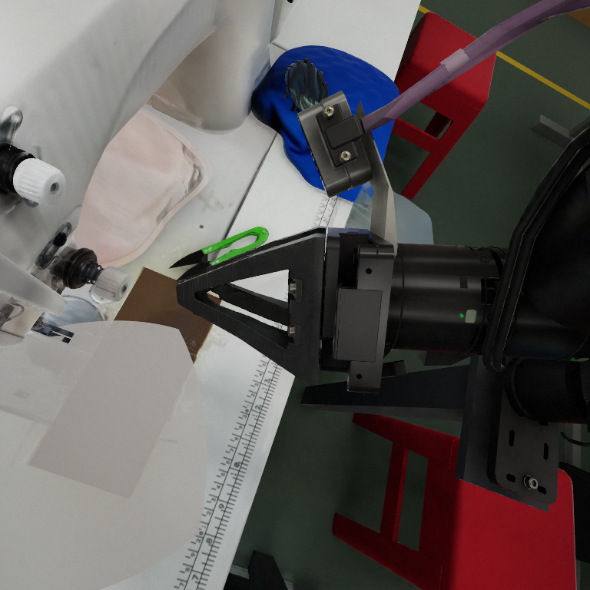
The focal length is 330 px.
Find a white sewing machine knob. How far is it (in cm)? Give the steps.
Position in the image: (33, 188)
Opposite edges: (30, 199), (48, 164)
Size in the image = sqrt((48 - 30)**2 + (199 - 164)**2) = 39 px
True size ~ 1.4 cm
Distance from the camera = focal length * true size / size in the image = 330 * 1.4 / 39 = 11.8 cm
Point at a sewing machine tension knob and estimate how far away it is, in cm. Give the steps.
Position in the image: (114, 276)
Opposite edges: (97, 277), (127, 290)
Size in the image = sqrt((127 - 97)**2 + (290 - 277)**2) = 33 px
True size ~ 1.9 cm
Distance from the camera = focal length * true size / size in the image = 330 * 1.9 / 33 = 19.0 cm
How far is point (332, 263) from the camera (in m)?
0.138
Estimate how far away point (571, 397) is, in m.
0.276
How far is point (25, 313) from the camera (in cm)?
18.8
